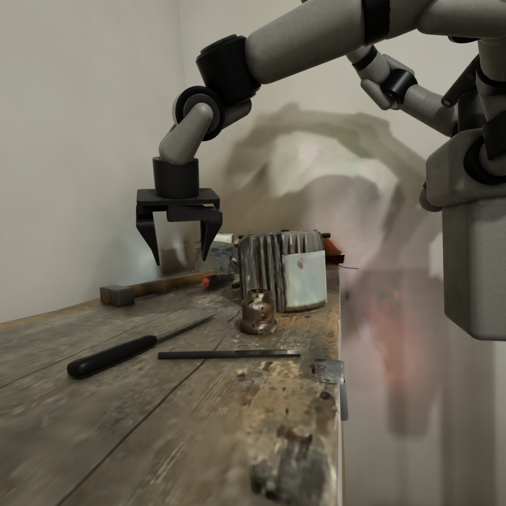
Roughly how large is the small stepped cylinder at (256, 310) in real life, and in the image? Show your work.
True size ≈ 6.1 cm
Edges: (255, 289), (259, 335)
Size in pixels = sqrt((259 - 255)^2 + (335 - 289)^2) = 46 px
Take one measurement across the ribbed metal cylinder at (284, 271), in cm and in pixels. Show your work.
True size ≈ 14.4 cm
Edges: (239, 275), (325, 269)
Size in pixels = sqrt((325 - 239)^2 + (275 - 269)^2) = 86 px
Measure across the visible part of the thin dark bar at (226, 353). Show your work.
True size ≈ 14.0 cm
Edges: (158, 355), (299, 352)
Size in pixels = sqrt((299 - 158)^2 + (355 - 352)^2) = 141 px
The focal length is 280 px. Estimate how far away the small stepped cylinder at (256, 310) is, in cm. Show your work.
Depth = focal length * true size / size in pixels = 280 * 6.1 / 46 = 37.1 cm
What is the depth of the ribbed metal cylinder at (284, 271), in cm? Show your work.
Depth = focal length * true size / size in pixels = 280 * 14.4 / 86 = 46.9 cm
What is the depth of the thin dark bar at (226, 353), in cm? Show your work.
Depth = focal length * true size / size in pixels = 280 * 14.0 / 141 = 27.8 cm
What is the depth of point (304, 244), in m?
0.442
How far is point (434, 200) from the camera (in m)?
0.662
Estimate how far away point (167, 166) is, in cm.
33.7
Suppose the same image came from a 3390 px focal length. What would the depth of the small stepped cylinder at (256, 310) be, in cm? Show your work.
Depth = focal length * true size / size in pixels = 3390 * 6.1 / 46 = 449.5 cm
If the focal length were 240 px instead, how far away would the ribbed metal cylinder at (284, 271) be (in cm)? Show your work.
Depth = focal length * true size / size in pixels = 240 * 14.4 / 86 = 40.2 cm
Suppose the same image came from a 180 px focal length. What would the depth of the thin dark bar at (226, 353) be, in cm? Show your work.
Depth = focal length * true size / size in pixels = 180 * 14.0 / 141 = 17.9 cm
